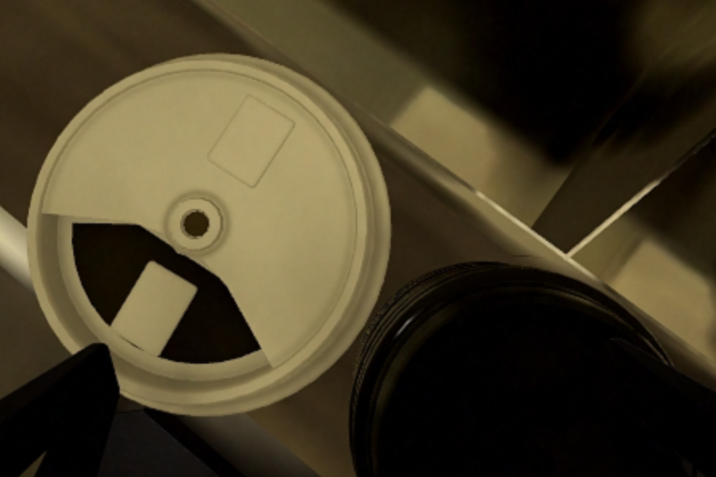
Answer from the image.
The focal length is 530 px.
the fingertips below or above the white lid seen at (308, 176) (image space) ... Below.
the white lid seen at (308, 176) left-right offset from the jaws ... 0.011 m to the left.
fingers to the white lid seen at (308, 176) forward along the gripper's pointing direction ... 0.033 m.
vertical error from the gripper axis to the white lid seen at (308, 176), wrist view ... 0.026 m up.
